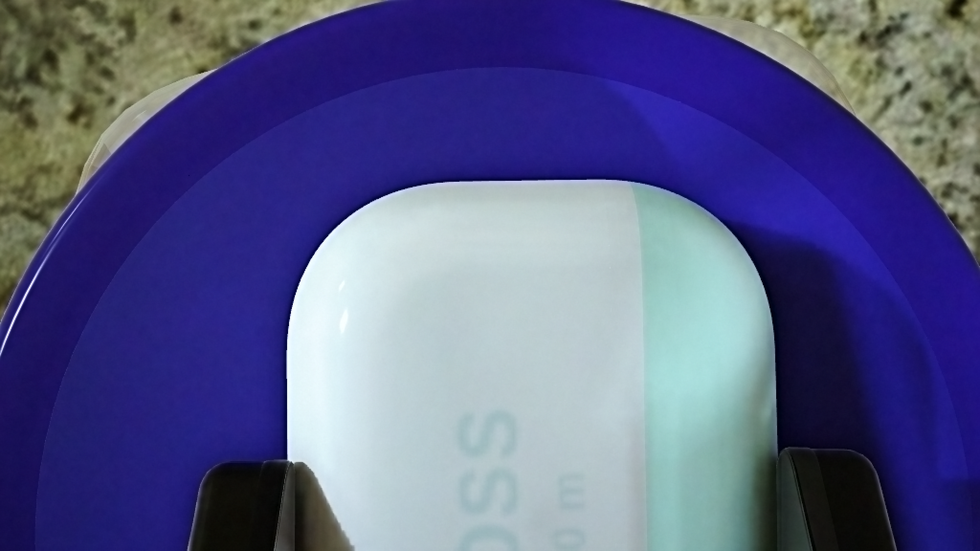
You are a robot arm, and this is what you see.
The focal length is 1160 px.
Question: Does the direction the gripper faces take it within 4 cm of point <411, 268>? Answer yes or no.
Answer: Yes.

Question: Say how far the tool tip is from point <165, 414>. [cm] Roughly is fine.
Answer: 4 cm.

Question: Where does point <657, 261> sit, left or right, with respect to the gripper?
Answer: Right.

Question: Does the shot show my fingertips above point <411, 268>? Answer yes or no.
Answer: No.

